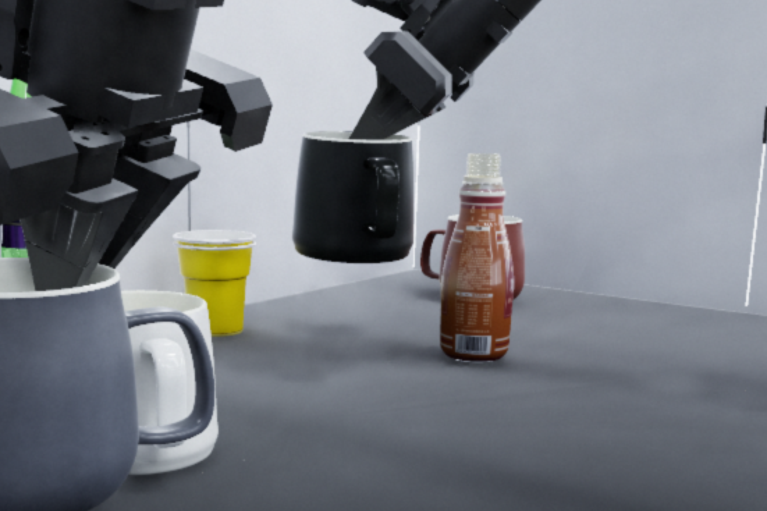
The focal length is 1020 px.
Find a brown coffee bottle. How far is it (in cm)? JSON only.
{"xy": [478, 305], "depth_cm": 81.2}
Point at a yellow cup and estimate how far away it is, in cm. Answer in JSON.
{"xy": [198, 237], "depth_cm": 94.6}
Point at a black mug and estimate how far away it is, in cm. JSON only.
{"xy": [344, 224], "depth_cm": 74.4}
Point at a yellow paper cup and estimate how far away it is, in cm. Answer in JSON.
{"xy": [223, 270], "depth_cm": 89.4}
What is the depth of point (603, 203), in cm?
117.6
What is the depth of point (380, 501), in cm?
53.6
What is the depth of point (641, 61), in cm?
112.3
